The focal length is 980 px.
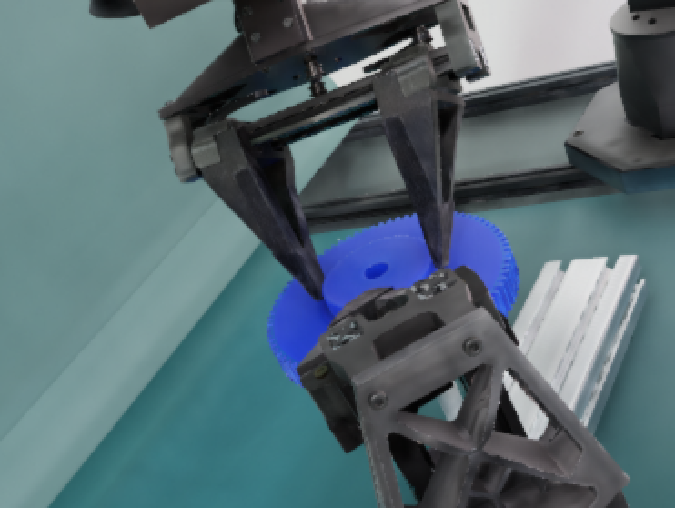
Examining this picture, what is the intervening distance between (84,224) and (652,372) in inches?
17.02

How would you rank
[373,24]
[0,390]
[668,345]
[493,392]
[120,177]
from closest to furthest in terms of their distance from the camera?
[493,392]
[373,24]
[668,345]
[0,390]
[120,177]

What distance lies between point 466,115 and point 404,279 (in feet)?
1.90

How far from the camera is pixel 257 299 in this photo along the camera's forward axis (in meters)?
0.86

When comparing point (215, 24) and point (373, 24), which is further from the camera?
point (215, 24)

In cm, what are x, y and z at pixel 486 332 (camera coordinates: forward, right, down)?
(26.4, 3.9, 2.1)

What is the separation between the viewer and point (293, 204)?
19.07 inches

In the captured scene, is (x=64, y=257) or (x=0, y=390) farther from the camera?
(x=64, y=257)

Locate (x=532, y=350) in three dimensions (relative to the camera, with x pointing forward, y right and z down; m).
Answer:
(0.594, 0.114, 0.057)

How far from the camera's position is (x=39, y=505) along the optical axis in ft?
2.20

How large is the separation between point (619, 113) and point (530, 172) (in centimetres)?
8.1

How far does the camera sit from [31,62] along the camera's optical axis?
74.1 centimetres

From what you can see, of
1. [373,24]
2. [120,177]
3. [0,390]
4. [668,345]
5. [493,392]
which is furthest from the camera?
[120,177]

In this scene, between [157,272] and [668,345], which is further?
[157,272]

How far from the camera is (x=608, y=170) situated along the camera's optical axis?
724mm

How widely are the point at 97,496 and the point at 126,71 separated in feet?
1.16

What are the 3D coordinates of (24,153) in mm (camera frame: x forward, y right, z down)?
(727, -236, -76)

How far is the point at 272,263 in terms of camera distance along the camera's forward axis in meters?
0.91

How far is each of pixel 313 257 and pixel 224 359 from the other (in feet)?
1.08

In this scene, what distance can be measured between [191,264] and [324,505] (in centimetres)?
30.7

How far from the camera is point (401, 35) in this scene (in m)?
0.48

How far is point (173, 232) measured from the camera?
0.84 m

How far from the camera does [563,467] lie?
0.27 meters
